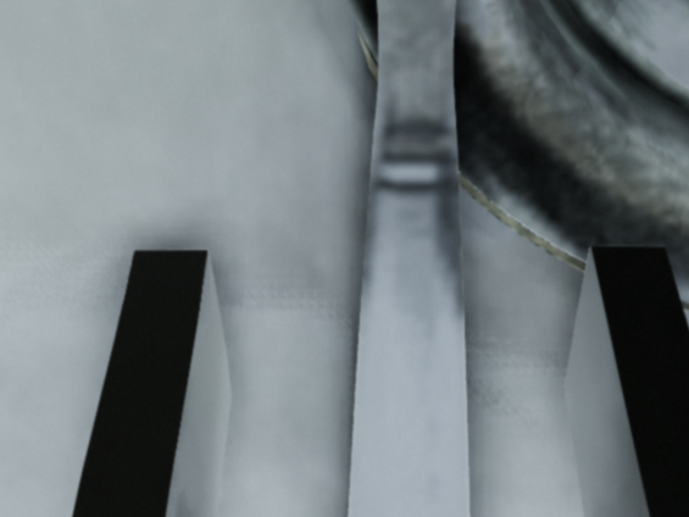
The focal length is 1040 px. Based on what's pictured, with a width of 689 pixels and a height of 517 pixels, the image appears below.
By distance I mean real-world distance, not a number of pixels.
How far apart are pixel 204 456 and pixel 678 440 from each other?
0.127 ft

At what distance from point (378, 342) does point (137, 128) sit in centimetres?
3.0

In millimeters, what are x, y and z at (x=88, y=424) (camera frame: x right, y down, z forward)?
(-29, 19, 120)

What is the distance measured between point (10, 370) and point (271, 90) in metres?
0.045

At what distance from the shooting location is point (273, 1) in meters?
0.089

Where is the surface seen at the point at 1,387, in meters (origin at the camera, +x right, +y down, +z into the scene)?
(-0.038, 0.014, 0.117)

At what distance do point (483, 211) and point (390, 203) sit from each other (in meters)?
0.019

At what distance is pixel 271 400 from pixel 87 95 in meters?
0.041

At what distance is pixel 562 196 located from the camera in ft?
0.333

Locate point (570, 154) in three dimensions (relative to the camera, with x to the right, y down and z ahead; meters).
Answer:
(0.022, -0.010, 0.099)

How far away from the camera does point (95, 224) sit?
0.338ft

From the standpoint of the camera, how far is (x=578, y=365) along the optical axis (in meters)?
0.098

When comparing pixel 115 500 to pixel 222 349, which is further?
pixel 222 349

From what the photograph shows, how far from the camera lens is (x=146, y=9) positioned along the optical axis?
8.9cm

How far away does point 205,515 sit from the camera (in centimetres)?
9.1

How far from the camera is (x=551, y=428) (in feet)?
0.393

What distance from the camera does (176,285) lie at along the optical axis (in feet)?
0.292

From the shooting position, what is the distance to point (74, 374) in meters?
0.115
